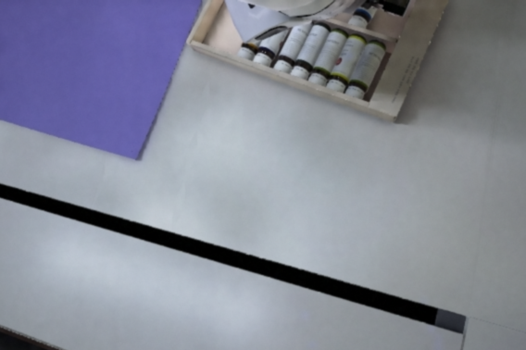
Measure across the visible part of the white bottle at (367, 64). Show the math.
True size ≈ 6.3 cm
Edge pixels: (358, 86), (379, 40)
Size in the image = √((379 - 358)² + (86 - 40)²) = 51 px
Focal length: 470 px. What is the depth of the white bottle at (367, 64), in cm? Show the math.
Distance from the camera = focal length × true size / size in the image = 470 × 6.3 / 51 = 58.1 cm
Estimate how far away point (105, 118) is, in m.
0.634
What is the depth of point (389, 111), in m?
0.530
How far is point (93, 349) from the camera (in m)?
0.560
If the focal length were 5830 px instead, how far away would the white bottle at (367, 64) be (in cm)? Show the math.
Distance from the camera = focal length × true size / size in the image = 5830 × 6.3 / 51 = 720.2 cm
